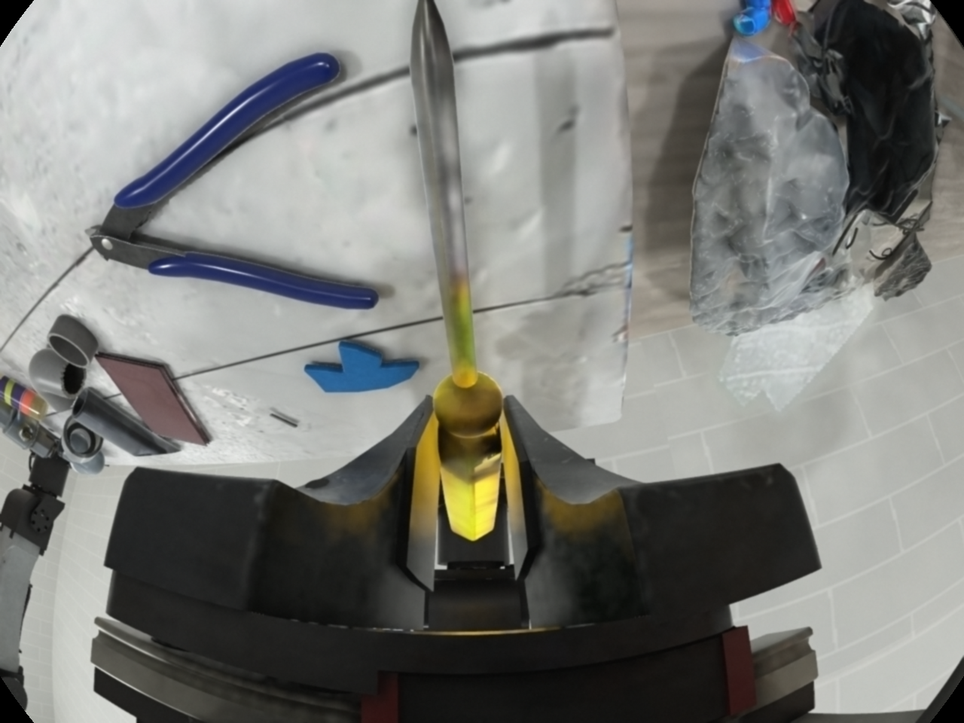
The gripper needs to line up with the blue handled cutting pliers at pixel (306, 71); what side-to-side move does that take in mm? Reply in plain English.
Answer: 34 mm to the left, more or less.
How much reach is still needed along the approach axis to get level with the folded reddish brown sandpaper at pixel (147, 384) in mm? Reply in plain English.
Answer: I'd say 27 mm.
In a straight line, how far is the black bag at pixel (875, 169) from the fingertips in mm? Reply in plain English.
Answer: I estimate 434 mm.
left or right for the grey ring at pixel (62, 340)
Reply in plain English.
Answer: The answer is left.
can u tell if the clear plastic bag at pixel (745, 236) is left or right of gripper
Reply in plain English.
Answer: I'm going with right.
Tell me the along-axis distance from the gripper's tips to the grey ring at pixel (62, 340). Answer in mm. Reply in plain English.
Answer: Close to 24 mm.
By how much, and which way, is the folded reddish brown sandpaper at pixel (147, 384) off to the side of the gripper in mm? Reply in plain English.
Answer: From here, 192 mm to the left.
